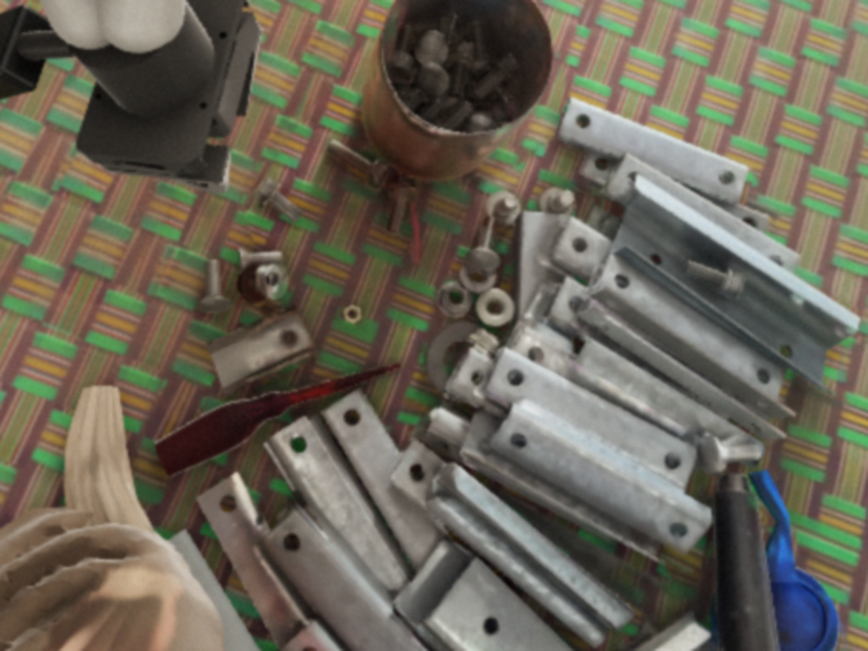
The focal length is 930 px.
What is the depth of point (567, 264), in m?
0.649
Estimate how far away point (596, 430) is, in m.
0.596
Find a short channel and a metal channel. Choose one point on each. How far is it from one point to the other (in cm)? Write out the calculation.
Short channel: at (689, 644), depth ≈ 60.5 cm
Metal channel: at (813, 327), depth ≈ 65.4 cm
Difference across the image ≈ 22.5 cm
Depth difference = 65.4 - 60.5 = 4.9 cm
Total distance = √(difference across the image² + depth difference²) = √(22.5² + 4.9²) = 23.0 cm
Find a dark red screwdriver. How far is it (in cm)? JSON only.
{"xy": [233, 419], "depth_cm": 60.2}
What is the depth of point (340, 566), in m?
0.578
